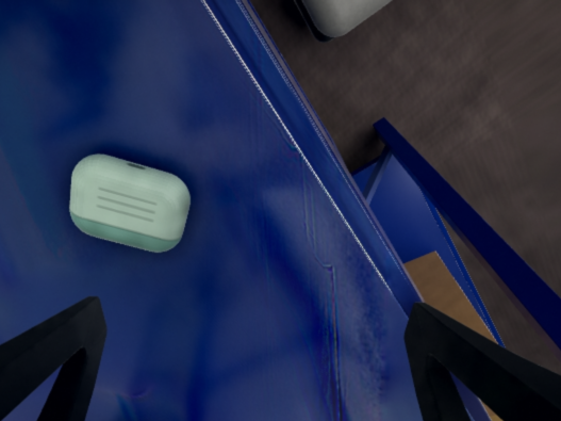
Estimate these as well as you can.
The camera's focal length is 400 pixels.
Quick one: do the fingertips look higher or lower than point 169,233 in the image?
Lower.
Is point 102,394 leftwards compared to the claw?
Yes.
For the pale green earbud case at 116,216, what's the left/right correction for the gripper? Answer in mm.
71 to the left
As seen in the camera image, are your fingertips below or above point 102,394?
Above.
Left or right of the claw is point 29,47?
left
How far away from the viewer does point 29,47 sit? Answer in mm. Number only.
182
